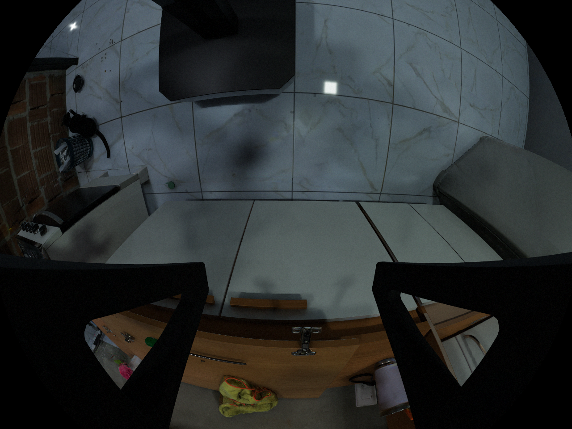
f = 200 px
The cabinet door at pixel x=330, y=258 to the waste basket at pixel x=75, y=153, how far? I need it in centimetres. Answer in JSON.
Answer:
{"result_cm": 167.4}
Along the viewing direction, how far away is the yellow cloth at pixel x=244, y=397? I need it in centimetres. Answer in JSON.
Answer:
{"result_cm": 42.4}
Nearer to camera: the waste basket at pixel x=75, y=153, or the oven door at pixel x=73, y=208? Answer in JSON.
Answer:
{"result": "oven door"}
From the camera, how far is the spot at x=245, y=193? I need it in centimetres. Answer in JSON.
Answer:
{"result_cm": 118.6}
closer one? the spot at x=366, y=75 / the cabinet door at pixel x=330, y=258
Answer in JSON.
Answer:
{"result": "cabinet door at pixel x=330, y=258"}
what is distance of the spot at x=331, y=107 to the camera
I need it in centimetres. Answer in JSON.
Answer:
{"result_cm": 95.1}
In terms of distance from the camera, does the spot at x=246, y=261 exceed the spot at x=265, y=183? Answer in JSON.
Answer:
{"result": false}
